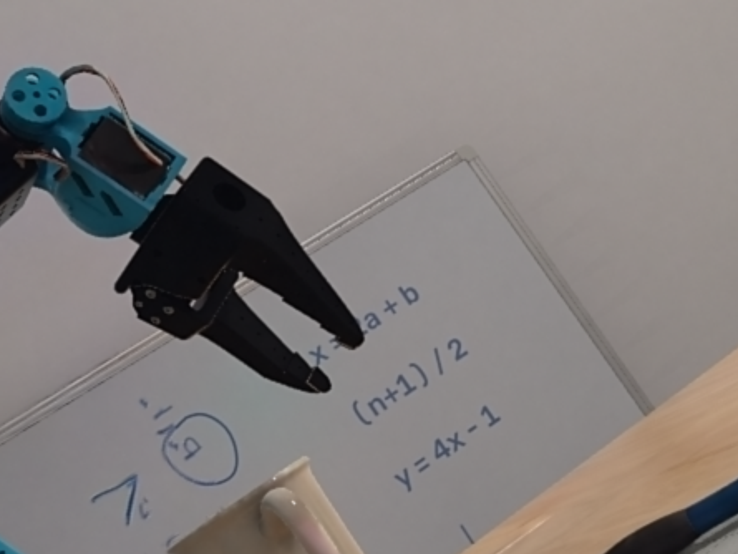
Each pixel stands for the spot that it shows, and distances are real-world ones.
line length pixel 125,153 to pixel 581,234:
1.3 m
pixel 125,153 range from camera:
0.7 m
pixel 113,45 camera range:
1.8 m
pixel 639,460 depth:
0.8 m
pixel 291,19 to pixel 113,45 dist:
0.2 m
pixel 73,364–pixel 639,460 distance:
1.0 m
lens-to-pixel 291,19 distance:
1.9 m
